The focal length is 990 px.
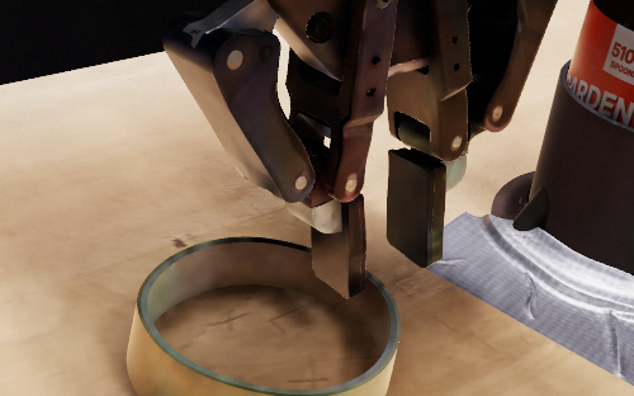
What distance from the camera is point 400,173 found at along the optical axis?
0.34 meters

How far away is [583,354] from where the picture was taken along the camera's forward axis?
352 millimetres

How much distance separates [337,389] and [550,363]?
0.10m

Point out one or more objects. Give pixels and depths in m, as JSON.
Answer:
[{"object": "black holder", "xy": [544, 258], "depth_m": 0.390}]

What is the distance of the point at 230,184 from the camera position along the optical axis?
41.6cm

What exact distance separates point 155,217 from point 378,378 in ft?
0.43

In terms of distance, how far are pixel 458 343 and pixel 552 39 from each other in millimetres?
309

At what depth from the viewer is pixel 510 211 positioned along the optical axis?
16.41 inches

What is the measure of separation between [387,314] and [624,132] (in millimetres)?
113

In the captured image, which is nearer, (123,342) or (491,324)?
(123,342)

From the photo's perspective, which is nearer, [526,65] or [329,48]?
[329,48]

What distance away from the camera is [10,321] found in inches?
12.84

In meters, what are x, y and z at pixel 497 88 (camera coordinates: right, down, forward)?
(0.058, -0.035, 0.321)

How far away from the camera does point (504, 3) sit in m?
0.32

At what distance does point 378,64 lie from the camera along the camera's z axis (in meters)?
0.28

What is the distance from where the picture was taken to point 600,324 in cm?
36.8

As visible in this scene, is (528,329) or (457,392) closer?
(457,392)

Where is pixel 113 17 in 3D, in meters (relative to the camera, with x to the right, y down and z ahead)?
(-0.152, -0.135, 0.735)
